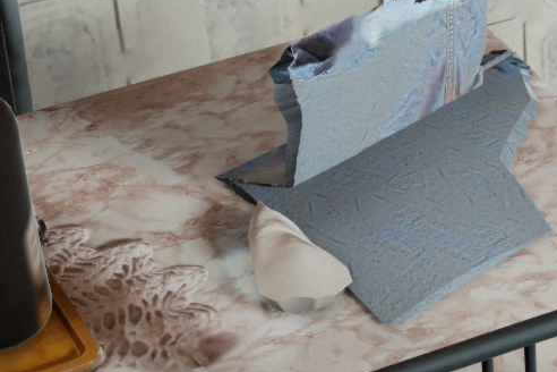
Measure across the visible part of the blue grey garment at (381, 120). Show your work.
Actual span ≈ 29.8 cm
Opposite edges: (324, 27), (476, 275)
Span in pixels = √((476 − 324)² + (275 − 27)²) = 291 px
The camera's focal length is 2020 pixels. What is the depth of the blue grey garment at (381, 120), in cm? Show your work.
Depth = focal length × actual span ÷ span in pixels = 2020 × 29.8 ÷ 291 = 206.9 cm
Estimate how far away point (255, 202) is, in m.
2.203
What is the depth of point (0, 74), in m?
2.583
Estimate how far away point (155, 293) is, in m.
2.069
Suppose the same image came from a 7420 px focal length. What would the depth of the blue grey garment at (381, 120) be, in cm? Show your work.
Depth = focal length × actual span ÷ span in pixels = 7420 × 29.8 ÷ 291 = 759.8 cm
